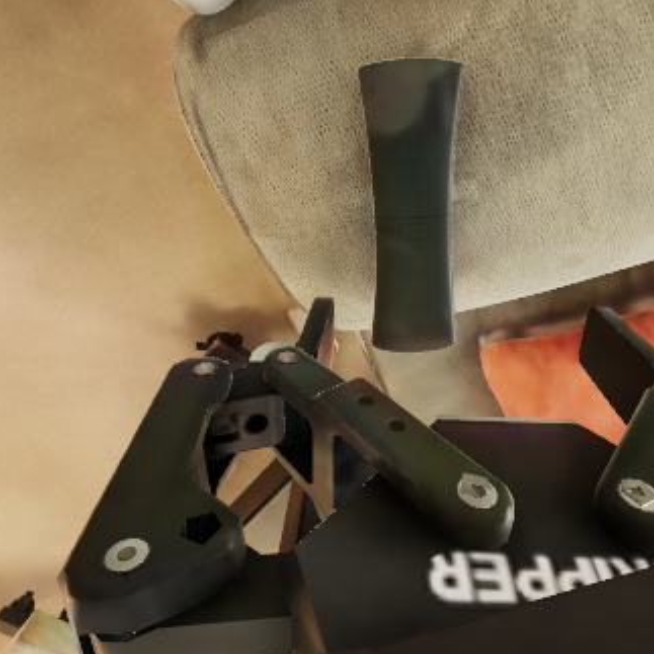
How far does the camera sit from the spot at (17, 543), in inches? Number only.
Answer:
58.8
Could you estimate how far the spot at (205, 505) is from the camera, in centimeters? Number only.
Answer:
7.8
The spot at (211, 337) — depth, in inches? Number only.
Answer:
42.9
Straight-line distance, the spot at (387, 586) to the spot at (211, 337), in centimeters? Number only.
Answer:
105.5
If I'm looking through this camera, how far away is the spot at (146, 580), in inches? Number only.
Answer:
2.7
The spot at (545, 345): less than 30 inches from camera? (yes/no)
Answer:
yes
